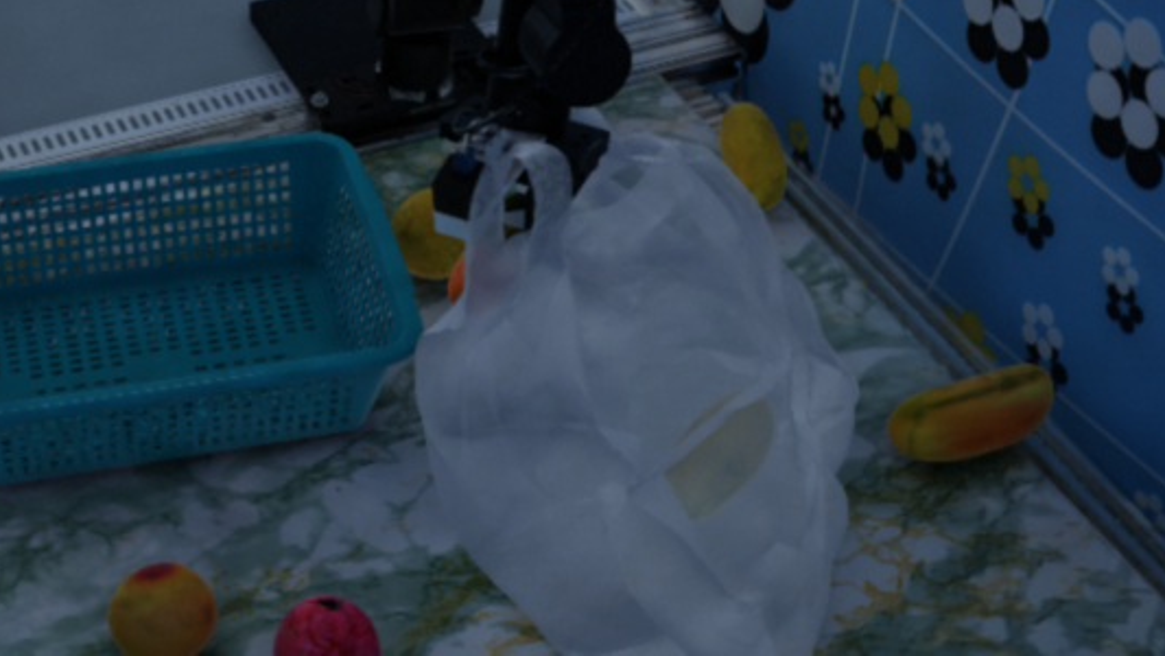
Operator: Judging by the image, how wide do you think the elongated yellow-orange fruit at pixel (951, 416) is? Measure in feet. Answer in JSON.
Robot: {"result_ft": 0.2}
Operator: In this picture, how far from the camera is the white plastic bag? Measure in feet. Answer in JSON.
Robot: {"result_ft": 4.2}
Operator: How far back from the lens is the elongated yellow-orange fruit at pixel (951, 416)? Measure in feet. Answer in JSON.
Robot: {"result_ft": 4.7}
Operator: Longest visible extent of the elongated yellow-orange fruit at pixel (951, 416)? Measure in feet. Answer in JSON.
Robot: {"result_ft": 0.4}
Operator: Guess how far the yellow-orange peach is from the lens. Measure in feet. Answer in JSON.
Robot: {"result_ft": 4.2}
